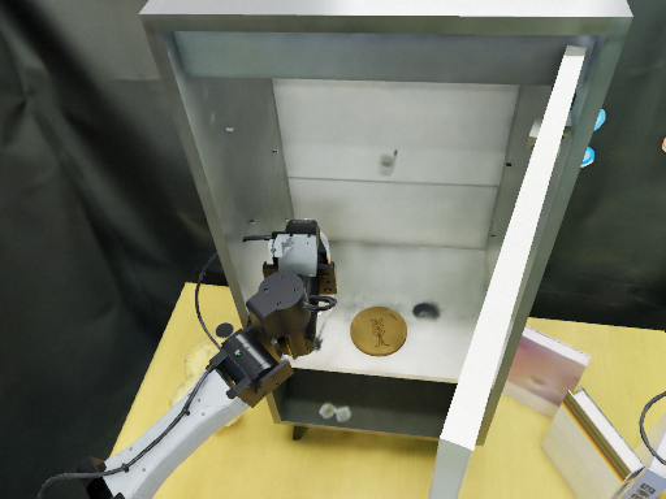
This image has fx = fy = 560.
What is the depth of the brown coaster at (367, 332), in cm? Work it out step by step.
True span: about 9.7 cm
Edge pixels: (350, 332), (407, 332)
Span in pixels = 407 - 350 = 57 px
Depth = focal length * true span / span in pixels = 560 * 9.7 / 57 = 95.3 cm
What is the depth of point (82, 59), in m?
1.184
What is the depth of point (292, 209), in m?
1.056
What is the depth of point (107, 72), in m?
1.210
